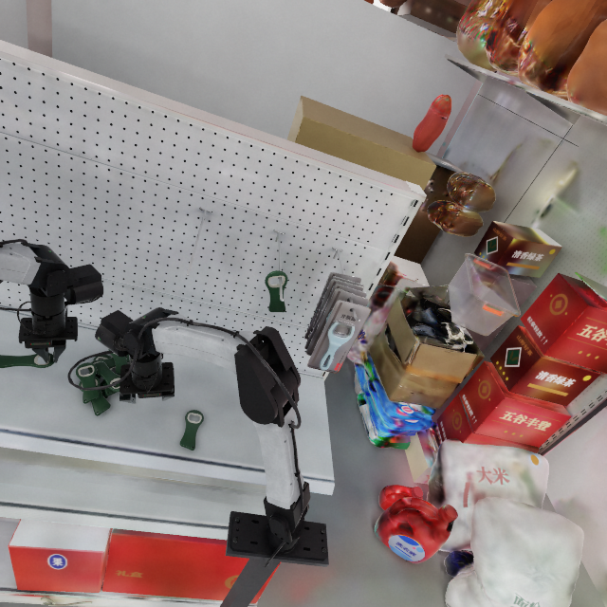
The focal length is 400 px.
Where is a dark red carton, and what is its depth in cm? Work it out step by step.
Pixel: (498, 243)
Edges: (486, 231), (549, 264)
Span in the image = √((549 - 486)² + (264 - 231)²) = 71 px
Physical span ≈ 38.1 cm
Distance from the camera = focal length × physical span / span in the image = 400 × 38.1 / 71 = 214.6 cm
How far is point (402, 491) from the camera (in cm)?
192.7
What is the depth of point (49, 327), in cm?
80.9
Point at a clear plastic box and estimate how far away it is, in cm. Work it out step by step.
Pixel: (489, 286)
Edges: (449, 283), (520, 312)
Span in the image = √((520 - 449)² + (312 - 283)²) = 77 px
Physical span ≈ 38.3 cm
Distance from the camera = focal length × physical span / span in the image = 400 × 38.3 / 77 = 199.0 cm
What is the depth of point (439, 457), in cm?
201.2
